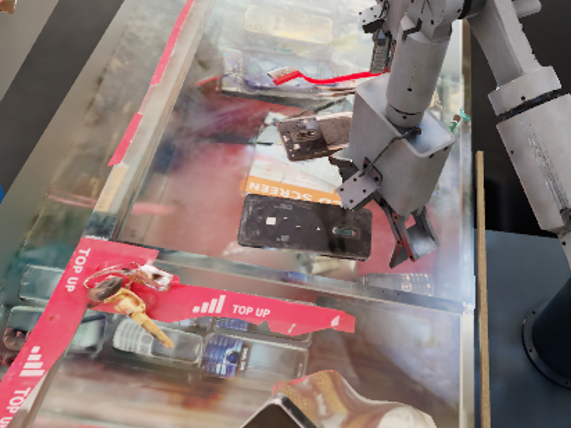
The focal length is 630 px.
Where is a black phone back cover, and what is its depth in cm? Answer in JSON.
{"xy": [293, 216], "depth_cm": 77.8}
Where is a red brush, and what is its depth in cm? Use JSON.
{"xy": [286, 76], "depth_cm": 92.4}
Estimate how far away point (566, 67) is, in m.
2.30
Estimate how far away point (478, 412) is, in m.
1.18
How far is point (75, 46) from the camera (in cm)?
198.8
